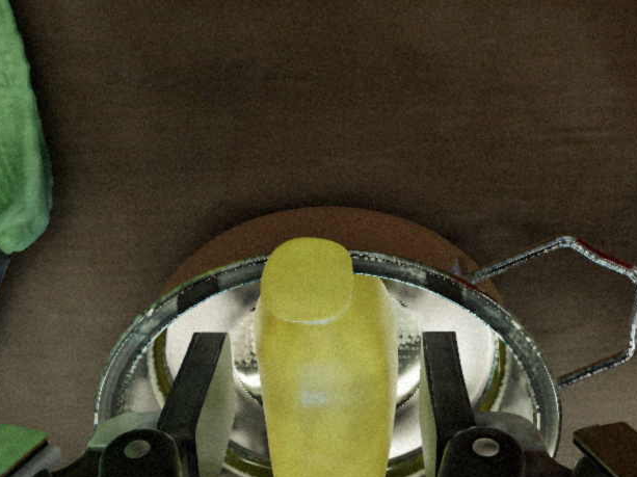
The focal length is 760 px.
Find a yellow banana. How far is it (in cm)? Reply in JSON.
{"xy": [310, 329], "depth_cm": 13.8}
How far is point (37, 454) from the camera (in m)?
0.117
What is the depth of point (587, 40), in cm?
14.6
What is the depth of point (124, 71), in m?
0.147
